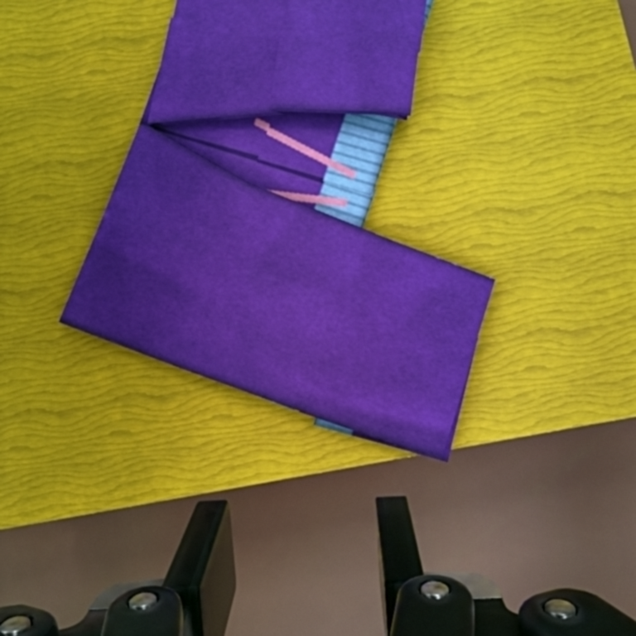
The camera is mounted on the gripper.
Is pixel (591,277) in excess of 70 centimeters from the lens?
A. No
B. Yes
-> A. No
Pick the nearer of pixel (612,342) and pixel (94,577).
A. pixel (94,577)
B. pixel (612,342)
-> B. pixel (612,342)
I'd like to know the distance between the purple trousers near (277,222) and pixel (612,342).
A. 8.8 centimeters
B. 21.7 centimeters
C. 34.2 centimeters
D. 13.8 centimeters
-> B. 21.7 centimeters
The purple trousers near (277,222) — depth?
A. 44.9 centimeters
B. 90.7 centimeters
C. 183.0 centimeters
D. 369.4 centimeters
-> A. 44.9 centimeters
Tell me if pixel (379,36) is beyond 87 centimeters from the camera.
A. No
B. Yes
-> A. No
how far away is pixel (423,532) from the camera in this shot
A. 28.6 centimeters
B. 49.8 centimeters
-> B. 49.8 centimeters
